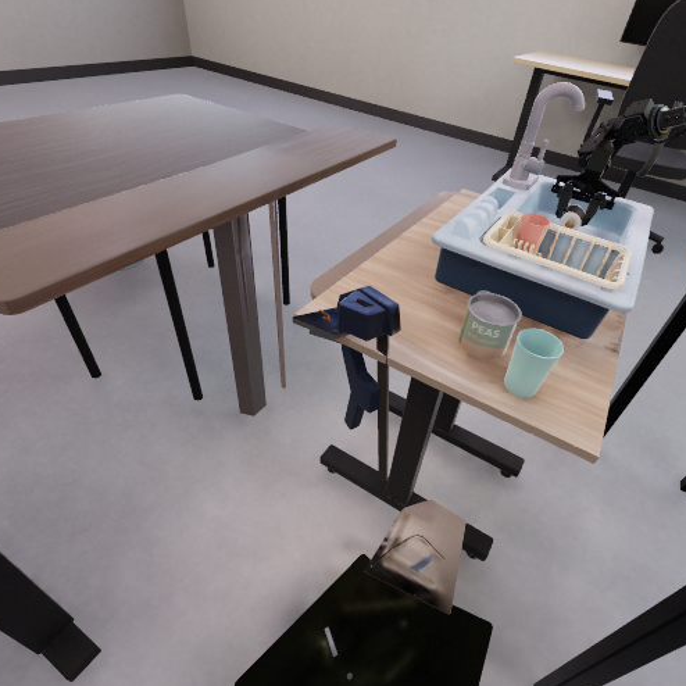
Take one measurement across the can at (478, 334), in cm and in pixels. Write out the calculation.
Actual size ≈ 6.0 cm
Edges: (461, 330), (509, 343)
Size in pixels = √((509 − 461)² + (343 − 330)²) = 50 px
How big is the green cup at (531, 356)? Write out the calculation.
Actual size ≈ 7.8 cm
Edges: (509, 390), (548, 332)
Size in pixels = √((548 − 509)² + (390 − 332)²) = 70 px
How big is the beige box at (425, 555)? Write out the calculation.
Actual size ≈ 18.8 cm
Edges: (407, 593), (448, 510)
Size in pixels = √((448 − 407)² + (593 − 510)²) = 93 px
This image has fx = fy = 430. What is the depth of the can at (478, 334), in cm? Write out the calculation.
Depth = focal length × actual size / size in pixels = 430 × 6.0 / 50 = 51.6 cm
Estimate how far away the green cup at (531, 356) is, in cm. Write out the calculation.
Depth = focal length × actual size / size in pixels = 430 × 7.8 / 70 = 47.9 cm
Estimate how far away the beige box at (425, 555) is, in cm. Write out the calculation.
Depth = focal length × actual size / size in pixels = 430 × 18.8 / 93 = 86.9 cm
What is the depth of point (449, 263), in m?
0.619
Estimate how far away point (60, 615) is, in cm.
80.7
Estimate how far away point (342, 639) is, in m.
0.719
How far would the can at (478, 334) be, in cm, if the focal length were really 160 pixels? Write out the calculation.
Depth = focal length × actual size / size in pixels = 160 × 6.0 / 50 = 19.2 cm
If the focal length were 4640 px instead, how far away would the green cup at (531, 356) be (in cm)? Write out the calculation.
Depth = focal length × actual size / size in pixels = 4640 × 7.8 / 70 = 517.0 cm
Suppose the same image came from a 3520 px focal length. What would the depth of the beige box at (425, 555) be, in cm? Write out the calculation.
Depth = focal length × actual size / size in pixels = 3520 × 18.8 / 93 = 711.6 cm
